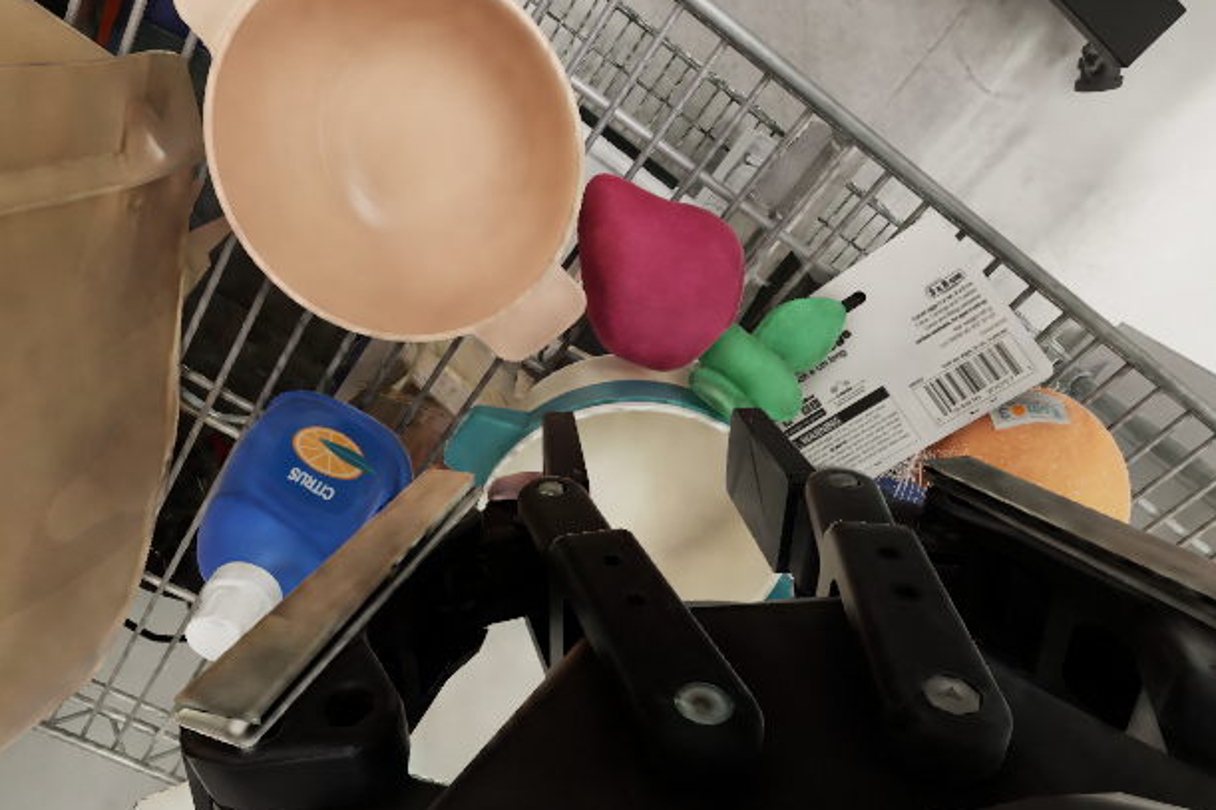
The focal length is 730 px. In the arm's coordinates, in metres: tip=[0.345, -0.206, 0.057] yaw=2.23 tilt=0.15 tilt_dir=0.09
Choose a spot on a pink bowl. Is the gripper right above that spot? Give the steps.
Pink bowl: at (355, 144)
Spot straight below the gripper: (627, 309)
Offset right in the image ≈ -0.104 m
Offset up in the image ≈ 0.049 m
Image right, in the arm's axes = (cos(yaw), sin(yaw)) = (cos(2.23), sin(2.23)) = (-0.612, 0.790)
Image up, in the arm's axes = (-sin(yaw), cos(yaw)) = (-0.790, -0.612)
Move = offset right * image right + offset up * image up = -0.104 * (-0.612, 0.790) + 0.049 * (-0.790, -0.612) = (0.025, -0.112) m
Target = tip + move = (0.345, -0.206) + (0.025, -0.112) = (0.370, -0.318) m
Distance to move = sqrt(0.025^2 + (-0.112)^2) = 0.115 m
Lined up (within 0.02 m)? 0.115 >= 0.02, so no
